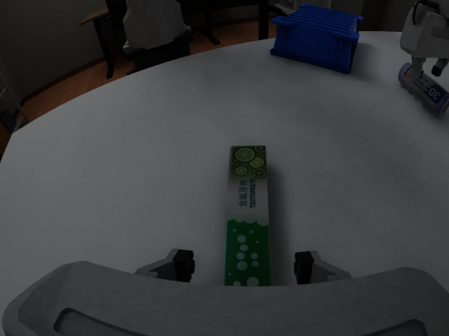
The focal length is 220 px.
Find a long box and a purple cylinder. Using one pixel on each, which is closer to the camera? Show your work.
Long box: pixel (251, 204), depth ≈ 17.3 cm
Purple cylinder: pixel (439, 105), depth ≈ 27.7 cm
Comparison: 17.3 < 27.7
Closer to the camera: long box
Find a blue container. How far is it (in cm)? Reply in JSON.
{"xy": [308, 39], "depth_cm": 36.1}
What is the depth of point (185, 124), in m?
0.278
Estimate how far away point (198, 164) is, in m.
0.234
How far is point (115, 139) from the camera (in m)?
0.262
